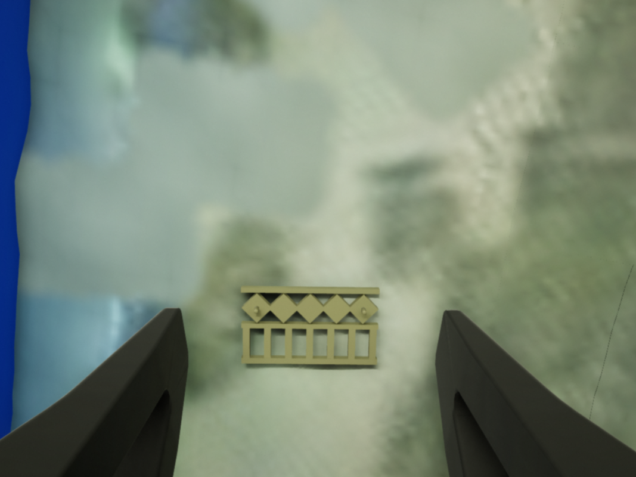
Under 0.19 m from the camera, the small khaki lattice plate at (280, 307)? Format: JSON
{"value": true}
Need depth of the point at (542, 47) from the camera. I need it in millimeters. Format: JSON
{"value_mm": 113}
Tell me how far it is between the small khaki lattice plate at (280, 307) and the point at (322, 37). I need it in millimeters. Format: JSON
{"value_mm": 54}
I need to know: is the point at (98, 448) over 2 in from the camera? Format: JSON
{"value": true}
